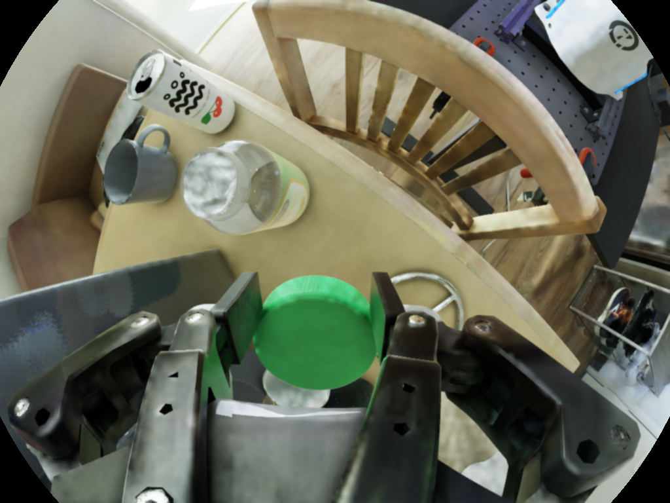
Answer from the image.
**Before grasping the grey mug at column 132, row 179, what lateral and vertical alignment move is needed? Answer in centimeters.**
30.1cm to the left; 6.7cm up

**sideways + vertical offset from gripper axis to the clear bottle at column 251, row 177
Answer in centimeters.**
5.0cm to the left; 5.0cm up

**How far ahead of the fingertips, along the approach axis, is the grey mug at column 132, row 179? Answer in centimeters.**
21.2cm

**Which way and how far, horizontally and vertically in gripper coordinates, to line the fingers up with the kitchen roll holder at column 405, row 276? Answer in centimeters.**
9.2cm to the right; 6.4cm down

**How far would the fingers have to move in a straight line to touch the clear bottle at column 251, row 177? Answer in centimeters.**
10.2cm

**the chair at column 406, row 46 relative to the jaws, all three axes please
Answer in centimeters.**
8.0cm to the right; 18.7cm up; 13.7cm forward

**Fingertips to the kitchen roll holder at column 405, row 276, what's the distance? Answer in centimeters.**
20.1cm

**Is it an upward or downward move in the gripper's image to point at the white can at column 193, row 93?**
Up

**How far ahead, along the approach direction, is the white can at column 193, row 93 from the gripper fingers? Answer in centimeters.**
13.5cm

